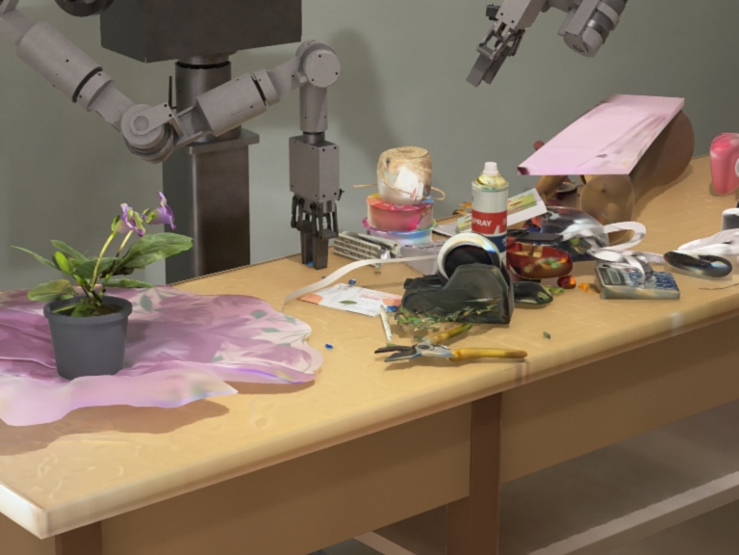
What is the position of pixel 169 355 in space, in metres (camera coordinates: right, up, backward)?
(-0.296, -0.115, -2.976)

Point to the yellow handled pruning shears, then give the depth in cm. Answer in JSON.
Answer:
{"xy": [430, 341], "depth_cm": 300.3}

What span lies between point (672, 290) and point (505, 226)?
0.946 ft

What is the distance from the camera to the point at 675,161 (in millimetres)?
3834

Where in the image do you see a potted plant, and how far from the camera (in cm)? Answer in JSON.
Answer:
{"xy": [95, 347], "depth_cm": 287.1}

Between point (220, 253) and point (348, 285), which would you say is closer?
point (348, 285)

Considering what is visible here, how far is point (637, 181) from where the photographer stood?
3658 millimetres

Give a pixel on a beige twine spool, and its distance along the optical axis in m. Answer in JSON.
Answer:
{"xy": [407, 178], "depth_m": 3.442}

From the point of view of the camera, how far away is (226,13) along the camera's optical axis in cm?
349.6

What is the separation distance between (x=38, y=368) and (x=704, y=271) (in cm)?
113.0

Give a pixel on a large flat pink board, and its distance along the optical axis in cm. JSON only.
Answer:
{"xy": [598, 149], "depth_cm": 349.0}

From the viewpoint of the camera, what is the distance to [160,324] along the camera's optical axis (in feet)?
10.18

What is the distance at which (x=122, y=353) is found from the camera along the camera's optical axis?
291.2 centimetres

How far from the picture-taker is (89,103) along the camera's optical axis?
3191 millimetres

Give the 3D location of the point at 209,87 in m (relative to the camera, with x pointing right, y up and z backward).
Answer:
(-0.284, 0.336, -3.552)

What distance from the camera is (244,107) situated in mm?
3224

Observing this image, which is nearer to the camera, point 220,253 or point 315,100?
point 315,100

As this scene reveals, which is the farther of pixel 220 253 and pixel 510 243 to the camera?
pixel 220 253

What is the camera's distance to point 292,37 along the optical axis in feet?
11.77

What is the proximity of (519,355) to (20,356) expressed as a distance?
29.04 inches

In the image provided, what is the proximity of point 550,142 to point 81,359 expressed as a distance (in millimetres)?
1042

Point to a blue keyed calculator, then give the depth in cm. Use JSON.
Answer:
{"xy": [656, 286], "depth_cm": 325.6}
